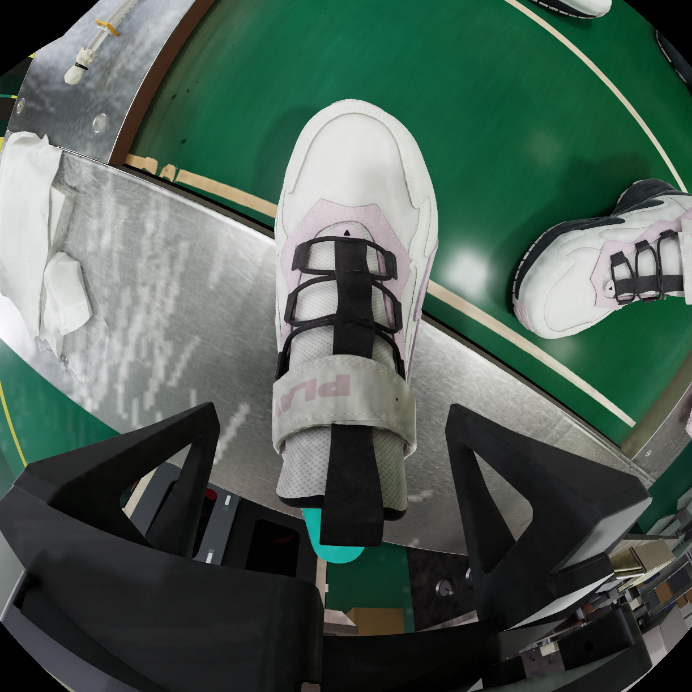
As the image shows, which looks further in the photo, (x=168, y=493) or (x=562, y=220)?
(x=168, y=493)

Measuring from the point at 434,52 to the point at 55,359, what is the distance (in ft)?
1.696

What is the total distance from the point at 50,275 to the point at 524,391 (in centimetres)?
46.5

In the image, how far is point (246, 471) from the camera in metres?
0.315

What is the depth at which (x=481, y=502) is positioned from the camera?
0.085 meters

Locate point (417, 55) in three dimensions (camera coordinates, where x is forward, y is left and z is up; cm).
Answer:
(16.4, -5.7, 23.7)

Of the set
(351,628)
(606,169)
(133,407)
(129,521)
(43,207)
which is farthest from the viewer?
(351,628)

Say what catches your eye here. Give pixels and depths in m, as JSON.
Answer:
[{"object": "white paper towels", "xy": [15, 259], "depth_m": 0.179}, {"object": "crumpled white rag", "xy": [69, 310], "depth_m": 0.211}, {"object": "white shoe", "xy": [579, 276], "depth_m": 0.182}]

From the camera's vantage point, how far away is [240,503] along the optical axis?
4.199 ft

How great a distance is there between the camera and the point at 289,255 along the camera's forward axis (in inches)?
5.60

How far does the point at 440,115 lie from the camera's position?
0.621ft

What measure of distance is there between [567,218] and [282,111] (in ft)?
0.888

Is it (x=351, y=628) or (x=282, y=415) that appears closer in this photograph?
(x=282, y=415)

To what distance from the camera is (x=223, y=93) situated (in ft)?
0.592

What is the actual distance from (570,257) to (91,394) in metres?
0.508

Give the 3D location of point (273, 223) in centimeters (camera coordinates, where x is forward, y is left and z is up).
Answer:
(23.5, 6.0, 10.2)

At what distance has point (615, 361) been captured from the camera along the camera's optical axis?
0.933ft

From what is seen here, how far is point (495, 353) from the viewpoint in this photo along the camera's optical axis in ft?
0.930
